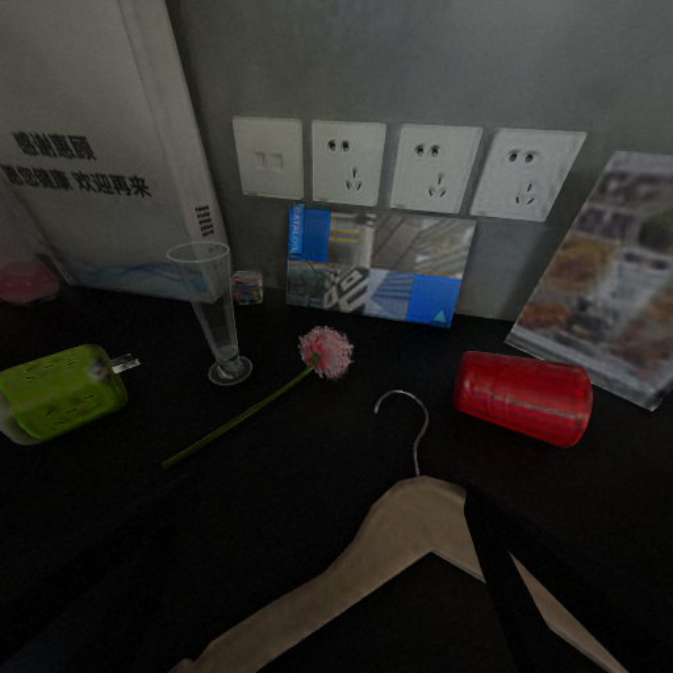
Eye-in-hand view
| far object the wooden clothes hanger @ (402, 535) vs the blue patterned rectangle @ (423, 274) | the blue patterned rectangle |
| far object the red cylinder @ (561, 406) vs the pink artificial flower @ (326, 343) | the pink artificial flower |
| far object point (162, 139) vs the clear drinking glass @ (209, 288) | point (162, 139) |
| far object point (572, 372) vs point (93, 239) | point (93, 239) |
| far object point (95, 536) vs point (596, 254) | point (596, 254) |
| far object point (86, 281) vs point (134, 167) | point (86, 281) |
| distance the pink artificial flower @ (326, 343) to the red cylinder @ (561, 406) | 20.8 cm |
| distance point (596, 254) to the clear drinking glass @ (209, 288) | 37.9 cm |
